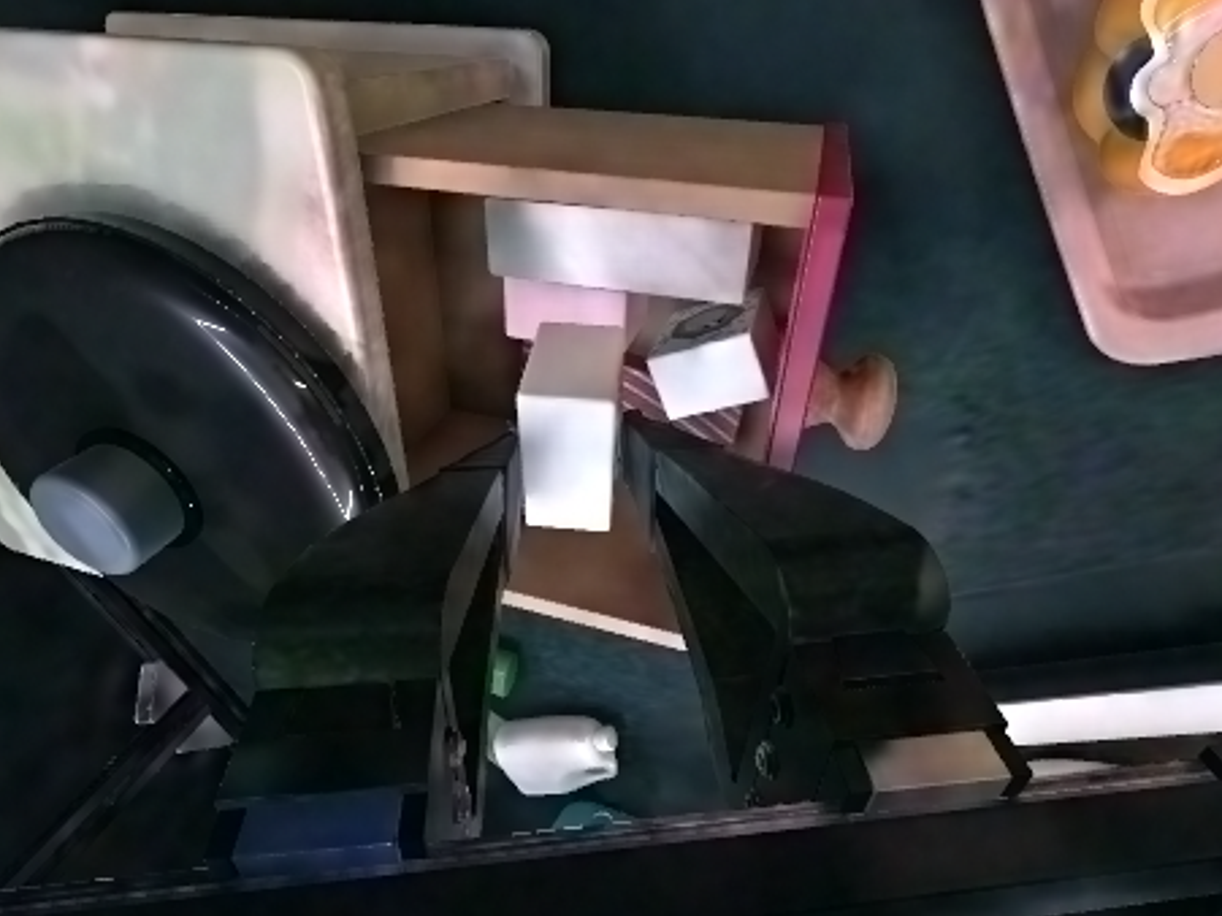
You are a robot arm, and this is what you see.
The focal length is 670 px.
(1) How big is the white rectangular block @ (570, 415) along its longest side? Measure in m. Use a full sentence.
Solution: Measured along its longest side, the white rectangular block @ (570, 415) is about 0.045 m.
(2) Any idea how wide the white rectangular block @ (570, 415) is? Measure in m. Use a full sentence.
Solution: Measured across, the white rectangular block @ (570, 415) comes to 0.020 m.
(3) Compute the depth of the black toy pot lid in camera coordinates. Measure in m. Use a full sentence.
Solution: The camera's distance to the black toy pot lid comes out to 0.129 m.
(4) What's the camera's distance to the white rectangular block @ (570, 415)? Measure in m. Use a full sentence.
Solution: The depth at the white rectangular block @ (570, 415) is 0.129 m.
